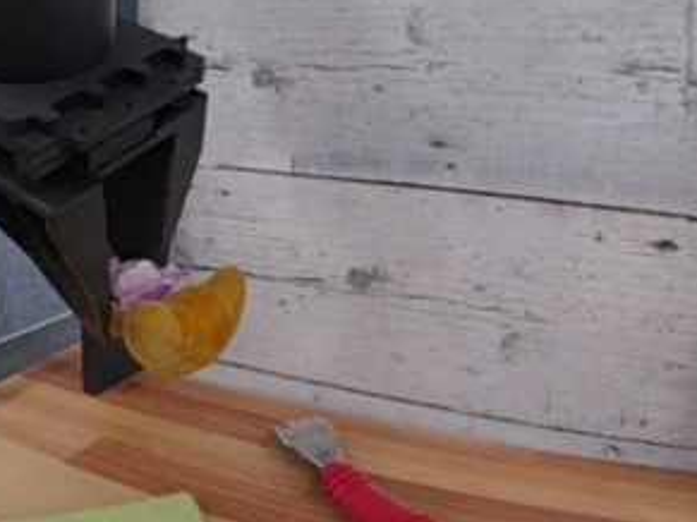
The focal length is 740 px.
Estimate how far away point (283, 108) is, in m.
0.348
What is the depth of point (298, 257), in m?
0.360
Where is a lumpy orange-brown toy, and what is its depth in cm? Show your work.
Location: (180, 322)
Edge pixels: (170, 375), (179, 271)
Span in pixels = sqrt((179 - 170)**2 + (375 - 271)**2) = 104 px
Physical span ~ 3.9 cm
Distance from the camera = focal length * physical span / span in pixels = 740 * 3.9 / 104 = 27.8 cm
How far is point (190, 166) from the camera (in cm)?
26.2
